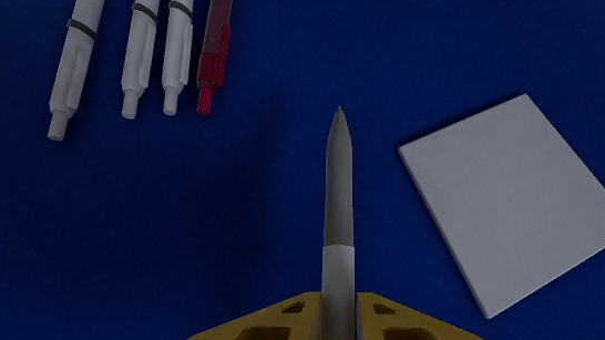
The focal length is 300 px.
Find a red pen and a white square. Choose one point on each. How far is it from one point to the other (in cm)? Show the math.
Red pen: pixel (206, 82), depth ≈ 14.0 cm
White square: pixel (498, 229), depth ≈ 12.9 cm
Offset across the image ≈ 14.8 cm
Depth offset = 14.0 - 12.9 = 1.1 cm
Distance = √(offset across the image² + depth offset²) = √(14.8² + 1.1²) = 14.8 cm
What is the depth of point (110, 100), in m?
0.145
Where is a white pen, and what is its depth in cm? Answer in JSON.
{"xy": [93, 3], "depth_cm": 15.2}
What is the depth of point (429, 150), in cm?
14.0
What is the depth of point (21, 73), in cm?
14.8
